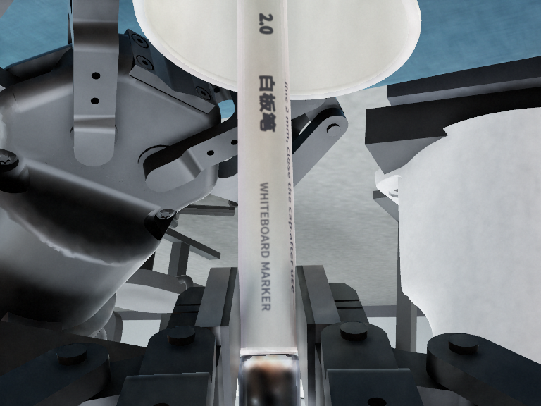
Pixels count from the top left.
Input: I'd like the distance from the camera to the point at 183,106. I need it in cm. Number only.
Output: 20.3
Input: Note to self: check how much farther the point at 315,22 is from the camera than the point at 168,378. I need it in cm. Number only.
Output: 11.4
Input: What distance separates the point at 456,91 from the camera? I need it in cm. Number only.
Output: 34.9
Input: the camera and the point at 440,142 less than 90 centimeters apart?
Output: Yes
